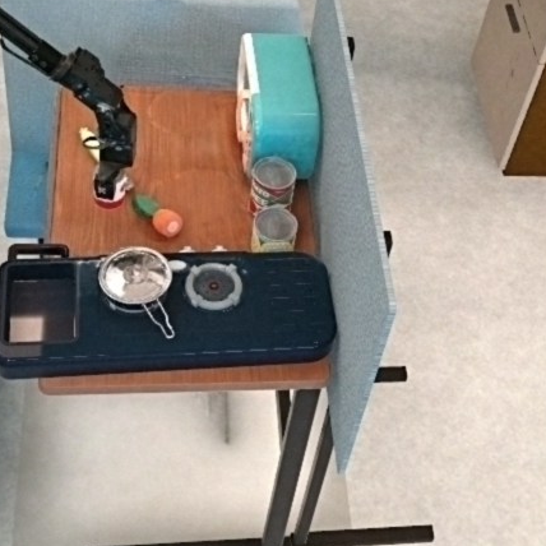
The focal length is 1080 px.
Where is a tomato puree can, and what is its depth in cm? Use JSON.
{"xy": [280, 193], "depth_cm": 165.3}
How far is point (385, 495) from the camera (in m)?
2.202
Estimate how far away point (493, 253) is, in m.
2.664
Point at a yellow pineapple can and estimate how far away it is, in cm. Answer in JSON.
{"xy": [269, 234], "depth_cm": 162.6}
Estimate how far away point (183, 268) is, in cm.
156.5
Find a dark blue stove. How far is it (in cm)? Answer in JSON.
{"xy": [257, 311], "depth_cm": 154.2}
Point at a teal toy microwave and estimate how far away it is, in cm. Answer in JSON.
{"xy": [274, 70], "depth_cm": 170.1}
